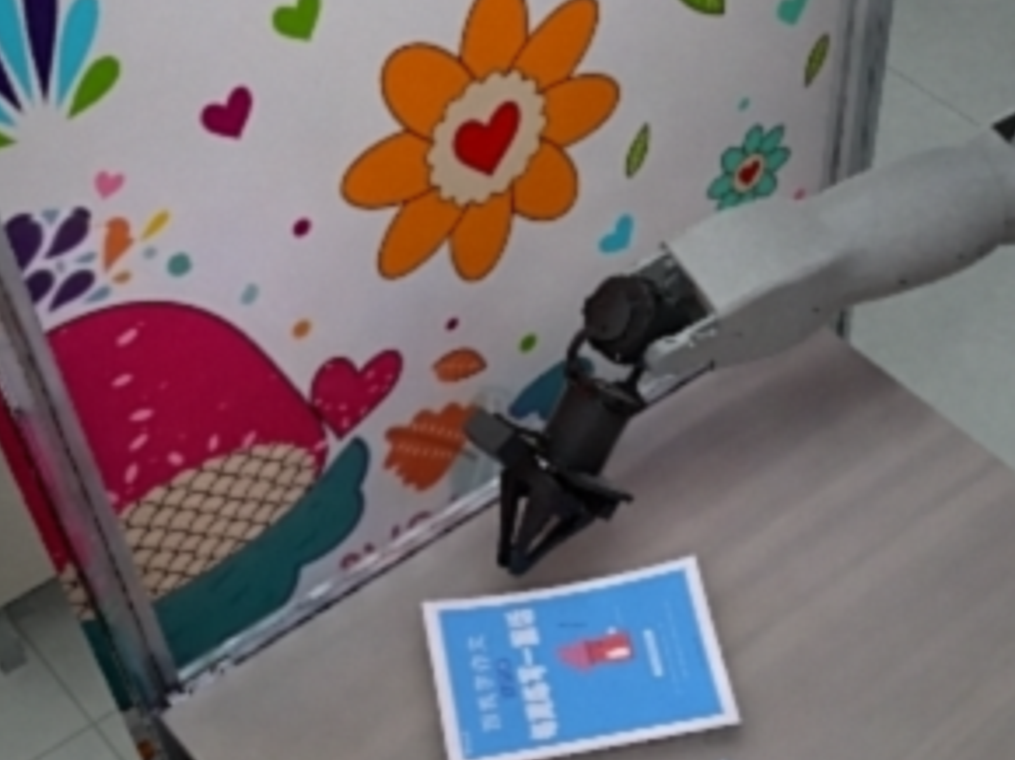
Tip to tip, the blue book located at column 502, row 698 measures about 0.22m.
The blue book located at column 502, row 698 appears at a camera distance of 1.30m.
